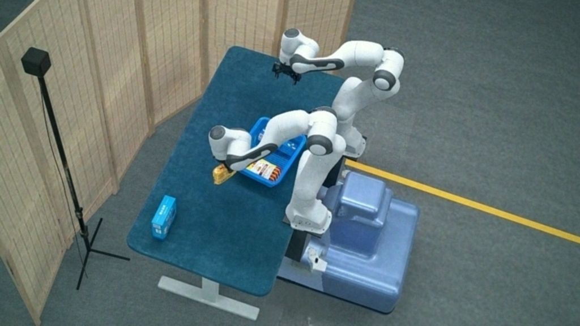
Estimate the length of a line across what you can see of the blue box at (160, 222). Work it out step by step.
Actual size ≈ 20.6 cm
Endpoints: (154, 237), (173, 197)
Size in pixels = √((173 − 154)² + (237 − 197)²) = 44 px
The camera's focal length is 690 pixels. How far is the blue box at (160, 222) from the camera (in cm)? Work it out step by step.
Depth = focal length × actual size ÷ size in pixels = 690 × 20.6 ÷ 44 = 323.0 cm
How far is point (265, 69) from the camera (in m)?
3.861
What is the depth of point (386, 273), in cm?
360.6
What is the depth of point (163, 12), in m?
3.726
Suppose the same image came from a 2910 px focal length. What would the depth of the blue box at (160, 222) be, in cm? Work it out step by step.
Depth = focal length × actual size ÷ size in pixels = 2910 × 20.6 ÷ 44 = 1362.4 cm
